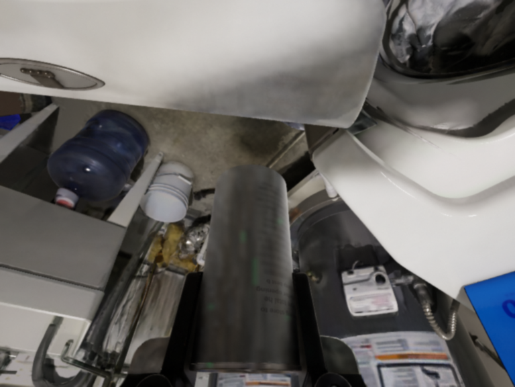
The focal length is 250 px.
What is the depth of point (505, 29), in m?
0.532
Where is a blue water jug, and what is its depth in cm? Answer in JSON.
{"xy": [102, 178], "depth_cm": 94.2}
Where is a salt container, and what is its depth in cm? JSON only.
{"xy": [253, 341], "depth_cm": 8.0}
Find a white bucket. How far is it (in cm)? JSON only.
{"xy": [163, 200], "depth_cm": 142.3}
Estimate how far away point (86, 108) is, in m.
1.170
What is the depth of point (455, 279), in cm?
32.3
